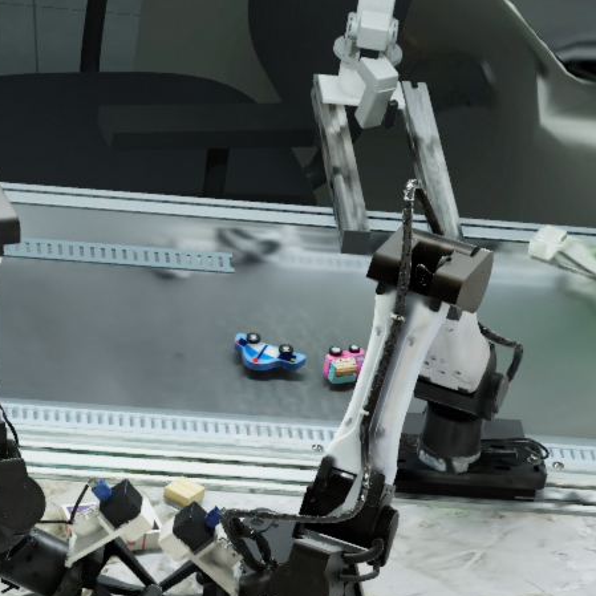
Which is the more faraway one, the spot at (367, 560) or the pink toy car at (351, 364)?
the pink toy car at (351, 364)

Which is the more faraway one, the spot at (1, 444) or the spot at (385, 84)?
the spot at (385, 84)

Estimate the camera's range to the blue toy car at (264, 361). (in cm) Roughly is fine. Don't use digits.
four hundred twenty-one centimetres

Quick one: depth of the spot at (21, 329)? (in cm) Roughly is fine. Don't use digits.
four hundred twenty-four centimetres

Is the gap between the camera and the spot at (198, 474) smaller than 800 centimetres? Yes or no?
yes

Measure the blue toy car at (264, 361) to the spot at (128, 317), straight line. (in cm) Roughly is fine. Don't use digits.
eighteen centimetres

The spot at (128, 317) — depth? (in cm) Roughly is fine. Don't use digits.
four hundred twenty-nine centimetres

